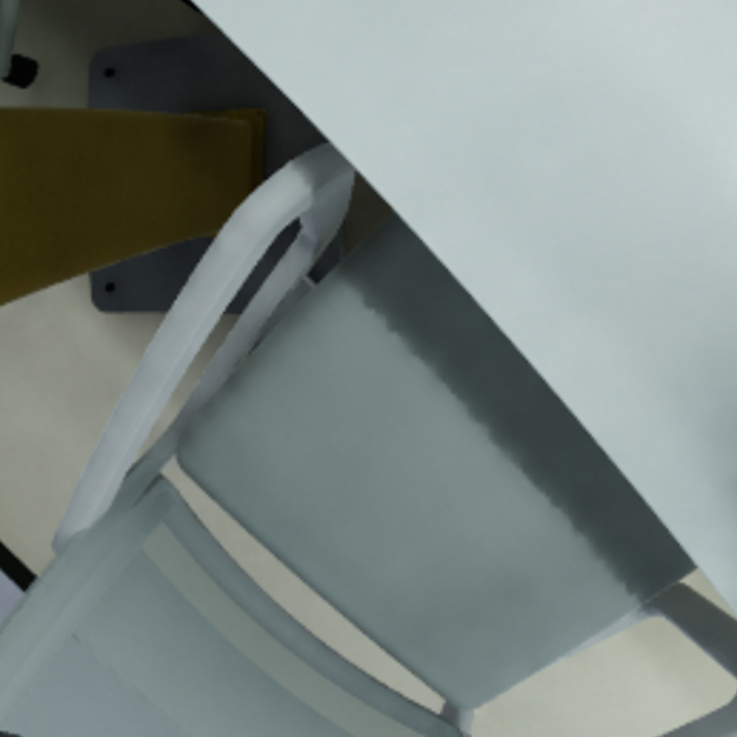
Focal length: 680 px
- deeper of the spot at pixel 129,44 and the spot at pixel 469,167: spot at pixel 129,44
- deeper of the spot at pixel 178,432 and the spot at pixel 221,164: spot at pixel 221,164
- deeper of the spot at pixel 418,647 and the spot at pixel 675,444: spot at pixel 418,647
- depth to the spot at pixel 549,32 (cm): 25.3
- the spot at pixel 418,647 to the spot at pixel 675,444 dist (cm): 46.1
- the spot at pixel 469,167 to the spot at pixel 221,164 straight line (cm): 69.3
